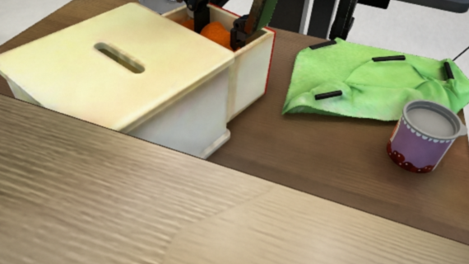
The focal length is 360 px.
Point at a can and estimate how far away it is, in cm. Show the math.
Position in the image: (435, 128)
Opposite edges: (394, 163), (447, 107)
Size in pixels = sqrt((447 - 394)**2 + (163 - 107)**2) = 77 px
Physical size ~ 7.9 cm
Depth = focal length * physical size / size in pixels = 360 * 7.9 / 77 = 36.9 cm
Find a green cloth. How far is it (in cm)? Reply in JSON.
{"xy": [350, 87], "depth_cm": 45.0}
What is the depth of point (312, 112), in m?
0.439
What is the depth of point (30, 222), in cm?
17.8
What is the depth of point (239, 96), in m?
0.402
